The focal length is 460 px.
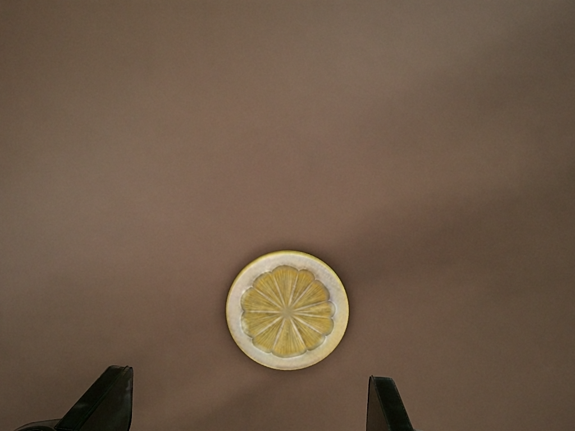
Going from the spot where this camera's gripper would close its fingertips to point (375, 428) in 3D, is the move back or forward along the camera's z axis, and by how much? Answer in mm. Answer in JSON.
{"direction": "back", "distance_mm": 23}

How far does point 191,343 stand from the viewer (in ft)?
0.76

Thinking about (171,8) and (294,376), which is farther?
(294,376)

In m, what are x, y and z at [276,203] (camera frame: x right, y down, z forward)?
(-0.005, -0.006, 0.223)

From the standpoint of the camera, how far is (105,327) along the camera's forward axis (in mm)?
232

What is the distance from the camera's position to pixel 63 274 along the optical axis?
0.751ft

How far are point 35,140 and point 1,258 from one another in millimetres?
62

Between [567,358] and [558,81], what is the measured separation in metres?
0.14

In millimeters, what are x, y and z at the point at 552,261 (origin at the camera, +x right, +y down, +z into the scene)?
(130, 22, 225)

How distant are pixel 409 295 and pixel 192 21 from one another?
168 millimetres

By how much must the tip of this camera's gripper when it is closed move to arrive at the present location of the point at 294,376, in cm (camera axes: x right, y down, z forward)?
(1.5, 2.3, 7.7)

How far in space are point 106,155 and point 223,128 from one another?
5.8 cm

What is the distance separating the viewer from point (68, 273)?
229mm

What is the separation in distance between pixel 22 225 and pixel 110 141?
61 millimetres

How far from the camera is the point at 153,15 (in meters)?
0.21

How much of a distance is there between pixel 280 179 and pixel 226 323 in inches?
3.05

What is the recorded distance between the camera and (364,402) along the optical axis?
9.26 inches

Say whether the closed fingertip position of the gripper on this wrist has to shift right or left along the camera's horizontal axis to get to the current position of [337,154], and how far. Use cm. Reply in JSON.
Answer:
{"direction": "right", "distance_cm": 3.5}

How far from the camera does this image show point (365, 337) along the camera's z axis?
23.1 cm

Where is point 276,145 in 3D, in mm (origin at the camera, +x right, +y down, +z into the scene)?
(-5, -34, 220)

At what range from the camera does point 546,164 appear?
0.22 m

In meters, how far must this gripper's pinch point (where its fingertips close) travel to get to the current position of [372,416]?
0.04

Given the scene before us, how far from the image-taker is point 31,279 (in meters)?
0.23
